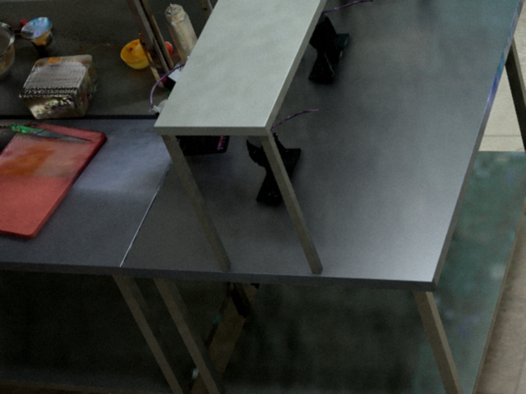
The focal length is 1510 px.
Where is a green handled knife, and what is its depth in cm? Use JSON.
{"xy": [50, 135], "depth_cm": 478.1}
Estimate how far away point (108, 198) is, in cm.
452.1
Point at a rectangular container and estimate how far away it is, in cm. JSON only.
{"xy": [57, 77], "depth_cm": 483.4}
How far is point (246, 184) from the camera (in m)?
4.390
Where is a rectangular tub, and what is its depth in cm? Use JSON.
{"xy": [50, 106], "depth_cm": 481.5}
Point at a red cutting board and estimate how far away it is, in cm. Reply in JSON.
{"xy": [51, 164], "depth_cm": 468.5}
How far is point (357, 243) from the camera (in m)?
4.088
